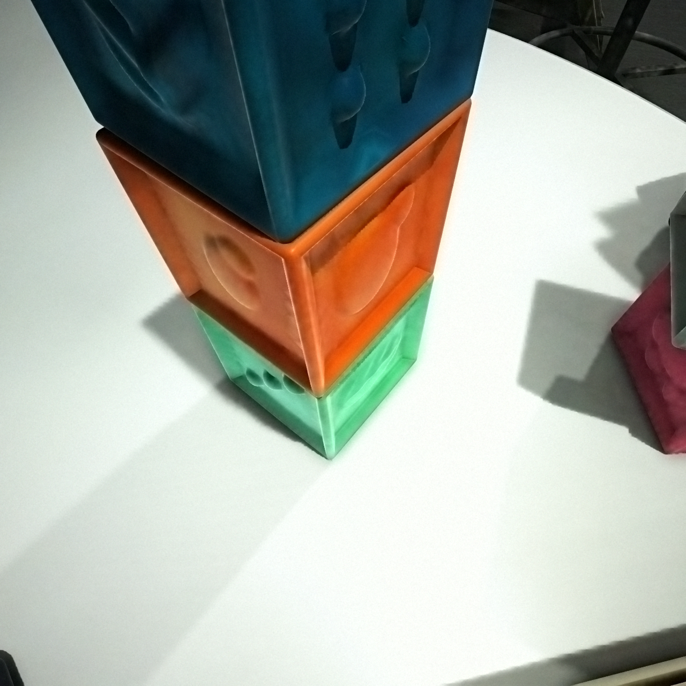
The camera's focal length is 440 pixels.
The camera's distance to the orange cube located at (336, 317) comes out to 10.1 cm.
The camera's distance to the spot at pixel (74, 327) comes out to 19.3 cm.
The camera's distance to the spot at pixel (71, 329) comes out to 19.2 cm.
